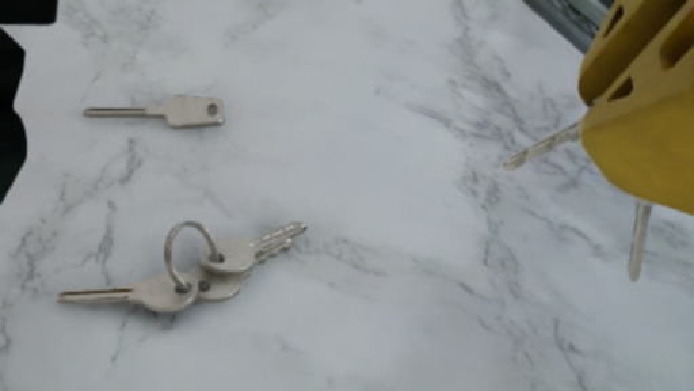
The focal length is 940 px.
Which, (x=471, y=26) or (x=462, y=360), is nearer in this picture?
(x=462, y=360)

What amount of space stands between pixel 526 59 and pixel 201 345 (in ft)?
0.752

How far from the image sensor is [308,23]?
0.437 meters

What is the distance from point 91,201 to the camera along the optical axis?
30.8cm

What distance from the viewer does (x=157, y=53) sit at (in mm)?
400

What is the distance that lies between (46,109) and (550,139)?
23.5cm

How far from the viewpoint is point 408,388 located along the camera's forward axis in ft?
0.815

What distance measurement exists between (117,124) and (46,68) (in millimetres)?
54

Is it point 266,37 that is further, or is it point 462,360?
point 266,37

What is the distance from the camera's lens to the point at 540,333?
0.888ft

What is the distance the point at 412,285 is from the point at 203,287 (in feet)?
0.204

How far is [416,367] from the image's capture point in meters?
0.255

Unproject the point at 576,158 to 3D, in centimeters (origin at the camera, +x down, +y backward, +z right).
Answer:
(-1.4, -35.4, 8.6)

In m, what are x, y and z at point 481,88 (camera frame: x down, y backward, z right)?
(-0.045, -0.395, 0.057)

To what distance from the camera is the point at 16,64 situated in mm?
142

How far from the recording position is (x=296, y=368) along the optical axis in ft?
0.825
